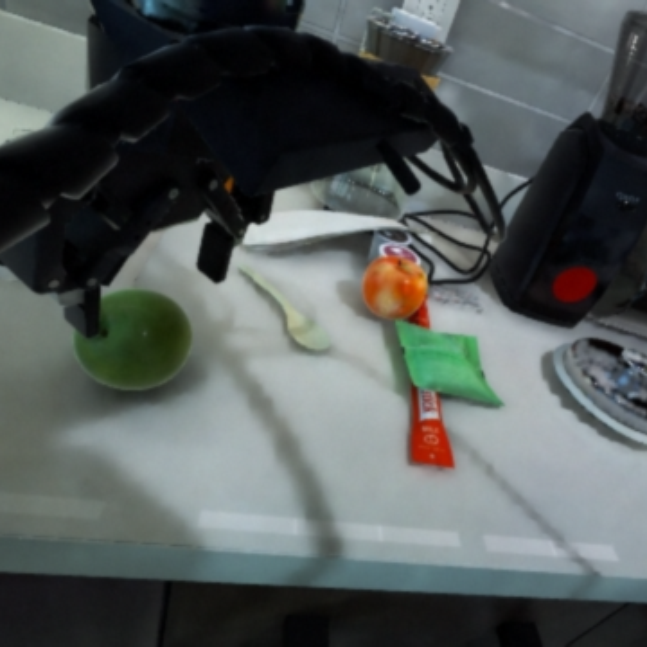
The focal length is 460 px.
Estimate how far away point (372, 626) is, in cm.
37.5
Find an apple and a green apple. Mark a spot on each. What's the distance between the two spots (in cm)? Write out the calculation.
Apple: pixel (392, 295), depth ≈ 45.6 cm
Green apple: pixel (135, 340), depth ≈ 28.4 cm
Gap across the image ≈ 17.1 cm
Depth gap = 45.6 − 28.4 = 17.2 cm
Total distance = √(gap across the image² + depth gap²) = √(17.1² + 17.2²) = 24.3 cm
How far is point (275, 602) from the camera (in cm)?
33.3
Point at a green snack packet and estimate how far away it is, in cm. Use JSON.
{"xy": [437, 367], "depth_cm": 42.4}
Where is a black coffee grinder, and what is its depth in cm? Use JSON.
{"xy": [584, 203], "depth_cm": 51.4}
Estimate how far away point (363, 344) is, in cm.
45.0
